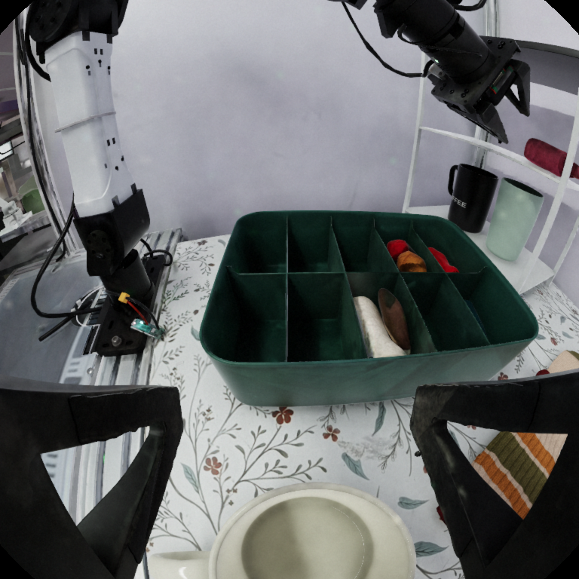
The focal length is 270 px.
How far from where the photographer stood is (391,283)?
271mm

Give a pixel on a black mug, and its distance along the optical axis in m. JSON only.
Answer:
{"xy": [472, 215], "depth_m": 0.390}

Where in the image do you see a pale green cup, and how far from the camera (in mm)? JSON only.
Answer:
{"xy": [515, 223], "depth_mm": 298}

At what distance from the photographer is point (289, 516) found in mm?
144

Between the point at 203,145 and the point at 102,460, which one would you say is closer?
the point at 102,460

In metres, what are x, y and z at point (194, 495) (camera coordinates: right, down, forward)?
(-0.075, 0.164, 0.158)

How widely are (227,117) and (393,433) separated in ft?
1.707

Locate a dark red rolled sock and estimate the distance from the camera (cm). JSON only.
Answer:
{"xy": [549, 160], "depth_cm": 20.0}

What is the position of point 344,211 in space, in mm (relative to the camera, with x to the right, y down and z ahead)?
(74, -105, 342)

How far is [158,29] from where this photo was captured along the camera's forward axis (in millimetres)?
258

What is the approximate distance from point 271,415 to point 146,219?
10.30 inches

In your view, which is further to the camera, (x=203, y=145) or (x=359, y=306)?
(x=203, y=145)

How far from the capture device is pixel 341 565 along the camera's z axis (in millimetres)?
111

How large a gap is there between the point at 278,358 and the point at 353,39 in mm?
556

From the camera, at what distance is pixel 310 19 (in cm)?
29.7

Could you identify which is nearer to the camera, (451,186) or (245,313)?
(245,313)

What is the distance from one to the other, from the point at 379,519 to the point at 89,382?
0.993ft

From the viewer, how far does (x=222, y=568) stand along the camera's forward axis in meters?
0.074

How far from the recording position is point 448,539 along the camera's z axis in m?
0.114

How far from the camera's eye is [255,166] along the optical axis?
0.472 meters
